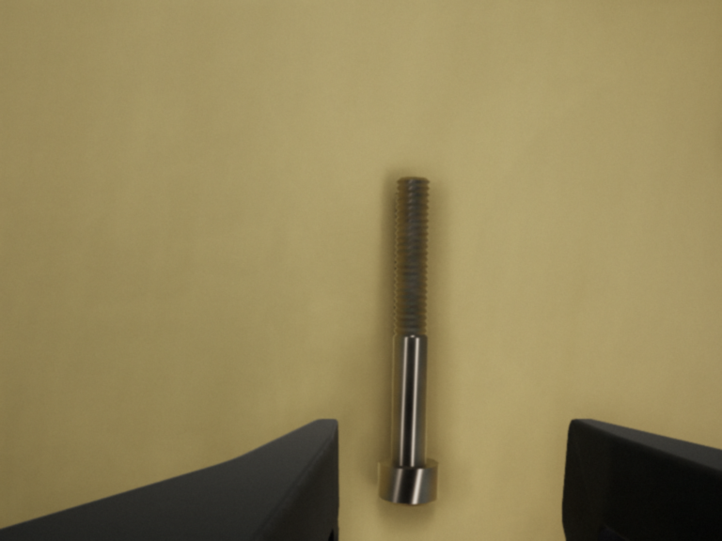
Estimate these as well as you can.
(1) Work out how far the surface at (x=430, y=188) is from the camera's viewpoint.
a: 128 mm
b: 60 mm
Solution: a
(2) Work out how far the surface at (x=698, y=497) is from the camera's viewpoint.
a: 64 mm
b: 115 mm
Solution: a
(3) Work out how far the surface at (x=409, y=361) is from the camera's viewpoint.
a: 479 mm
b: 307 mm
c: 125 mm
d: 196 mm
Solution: c
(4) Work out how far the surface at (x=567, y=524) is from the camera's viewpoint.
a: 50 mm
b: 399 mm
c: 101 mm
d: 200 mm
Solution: c
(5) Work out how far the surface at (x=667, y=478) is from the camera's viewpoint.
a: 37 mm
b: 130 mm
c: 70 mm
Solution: c
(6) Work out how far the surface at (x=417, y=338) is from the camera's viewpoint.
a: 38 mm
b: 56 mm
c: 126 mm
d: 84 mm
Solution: c
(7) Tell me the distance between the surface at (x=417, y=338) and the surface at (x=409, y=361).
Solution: 4 mm
